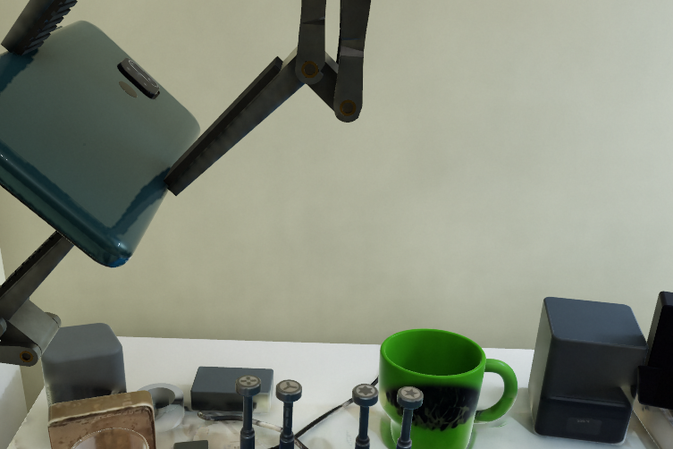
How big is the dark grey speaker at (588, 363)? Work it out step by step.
Actual size ≈ 13.7 cm
Edges: (575, 440), (599, 301)
Apparent size = √((599 - 575)² + (440 - 301)²) = 141 px
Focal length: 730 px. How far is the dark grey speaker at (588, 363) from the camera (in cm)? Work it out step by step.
Distance = focal length × actual size / apparent size = 730 × 13.7 / 141 = 70.9 cm
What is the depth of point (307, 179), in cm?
78.7
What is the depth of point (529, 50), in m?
0.74
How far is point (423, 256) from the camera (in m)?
0.83
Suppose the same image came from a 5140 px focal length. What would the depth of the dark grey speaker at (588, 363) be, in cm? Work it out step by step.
Distance = focal length × actual size / apparent size = 5140 × 13.7 / 141 = 499.4 cm
